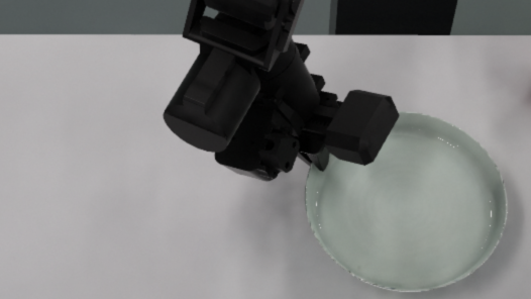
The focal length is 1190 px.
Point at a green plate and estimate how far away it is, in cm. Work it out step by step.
Pixel: (423, 191)
Endpoints: (328, 255), (492, 158)
Span in the image = sqrt((492 - 328)^2 + (255 - 158)^2) = 191 px
Actual span: about 17.9 cm
Depth = focal length * actual span / span in the image = 1190 * 17.9 / 191 = 111.5 cm
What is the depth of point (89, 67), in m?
1.23
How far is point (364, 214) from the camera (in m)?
1.09
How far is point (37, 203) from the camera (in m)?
1.15
